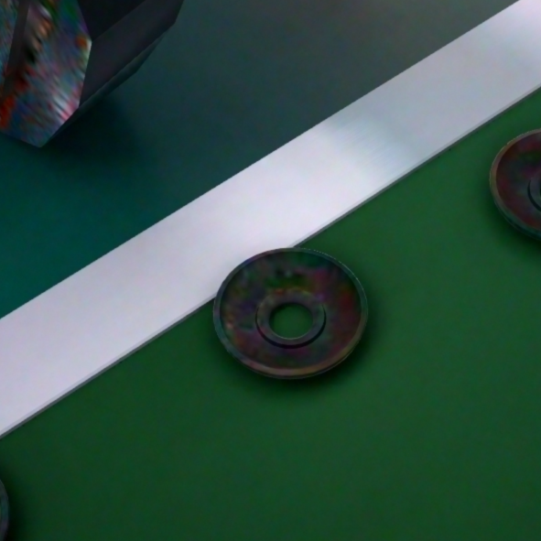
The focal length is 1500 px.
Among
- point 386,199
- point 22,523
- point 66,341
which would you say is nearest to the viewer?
point 22,523

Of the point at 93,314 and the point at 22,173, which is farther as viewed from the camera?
the point at 22,173

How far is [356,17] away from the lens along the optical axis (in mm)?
466

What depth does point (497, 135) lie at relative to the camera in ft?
1.44

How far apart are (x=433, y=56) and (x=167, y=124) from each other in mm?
84

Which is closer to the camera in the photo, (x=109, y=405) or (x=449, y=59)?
(x=109, y=405)

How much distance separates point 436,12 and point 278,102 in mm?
61

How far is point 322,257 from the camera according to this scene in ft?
1.33

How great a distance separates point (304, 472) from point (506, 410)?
0.06 metres

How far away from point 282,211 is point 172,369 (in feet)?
0.19

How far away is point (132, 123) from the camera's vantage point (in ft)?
1.46

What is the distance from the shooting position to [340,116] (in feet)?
1.45

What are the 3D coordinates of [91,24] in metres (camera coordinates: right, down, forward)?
(-0.043, -0.060, 0.363)

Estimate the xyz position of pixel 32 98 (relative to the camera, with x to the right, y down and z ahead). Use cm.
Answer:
(-6.5, -4.7, 41.1)

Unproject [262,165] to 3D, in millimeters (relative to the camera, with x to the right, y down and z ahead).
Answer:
(-2, -30, 432)

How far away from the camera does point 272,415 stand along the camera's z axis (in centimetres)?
38.7

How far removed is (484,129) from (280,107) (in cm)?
6.1

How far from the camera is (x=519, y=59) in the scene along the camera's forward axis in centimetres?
45.2

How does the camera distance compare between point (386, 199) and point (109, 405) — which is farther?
point (386, 199)

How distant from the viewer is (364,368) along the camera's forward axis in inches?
15.53

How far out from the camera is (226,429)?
385 mm

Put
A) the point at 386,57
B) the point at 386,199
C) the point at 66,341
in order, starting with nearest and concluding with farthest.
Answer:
the point at 66,341, the point at 386,199, the point at 386,57

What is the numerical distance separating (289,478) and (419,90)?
0.436ft
